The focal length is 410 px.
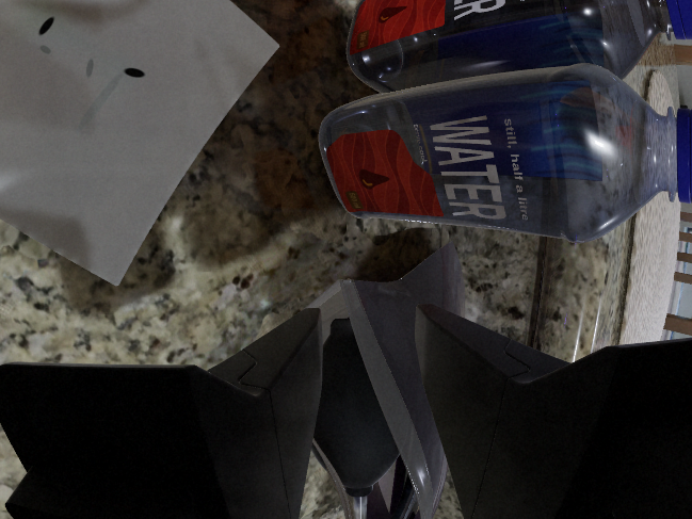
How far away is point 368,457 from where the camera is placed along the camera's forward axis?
0.566 ft

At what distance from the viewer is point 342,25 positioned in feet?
0.677

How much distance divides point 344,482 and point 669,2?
0.248m

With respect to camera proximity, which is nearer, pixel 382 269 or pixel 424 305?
pixel 424 305

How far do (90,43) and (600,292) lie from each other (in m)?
0.247

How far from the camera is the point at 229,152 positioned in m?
0.177

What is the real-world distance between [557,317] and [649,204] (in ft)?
0.466

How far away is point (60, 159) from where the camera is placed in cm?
9.4

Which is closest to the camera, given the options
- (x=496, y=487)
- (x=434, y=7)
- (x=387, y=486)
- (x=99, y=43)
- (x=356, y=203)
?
(x=496, y=487)

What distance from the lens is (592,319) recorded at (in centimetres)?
19.6

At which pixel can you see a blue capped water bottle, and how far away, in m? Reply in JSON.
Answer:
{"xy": [579, 143], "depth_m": 0.106}

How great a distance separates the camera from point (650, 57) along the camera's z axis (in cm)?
27.7

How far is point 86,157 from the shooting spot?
0.099 meters

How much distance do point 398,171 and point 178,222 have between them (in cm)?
9.4

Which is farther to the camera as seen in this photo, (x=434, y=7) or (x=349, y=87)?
(x=349, y=87)

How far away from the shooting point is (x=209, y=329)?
18.0cm

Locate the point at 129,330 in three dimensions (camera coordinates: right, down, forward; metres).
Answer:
(-0.091, 0.028, 0.156)

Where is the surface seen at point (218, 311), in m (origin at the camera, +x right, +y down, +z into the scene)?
(-0.059, 0.023, 0.182)
